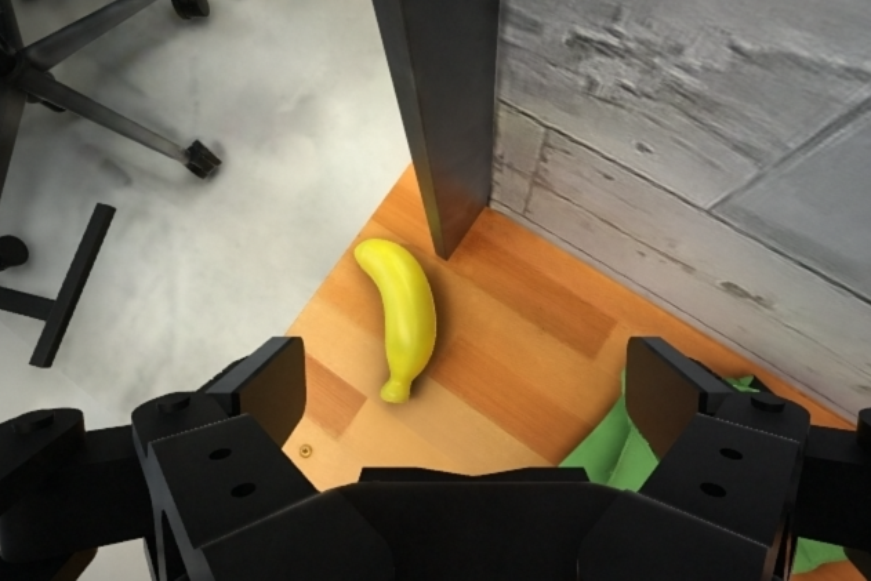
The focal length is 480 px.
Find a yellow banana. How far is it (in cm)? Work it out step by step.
Position in the image: (416, 305)
Endpoints: (387, 240), (413, 379)
Span in the image = √((413 - 387)² + (379 - 240)²) = 141 px
Actual span ≈ 8.0 cm
Distance from the camera = focal length × actual span / span in the image = 480 × 8.0 / 141 = 27.2 cm
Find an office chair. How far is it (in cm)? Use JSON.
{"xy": [0, 64], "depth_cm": 84.2}
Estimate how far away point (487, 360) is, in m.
0.281
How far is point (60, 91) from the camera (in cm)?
86.9
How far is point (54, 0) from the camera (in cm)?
109.5
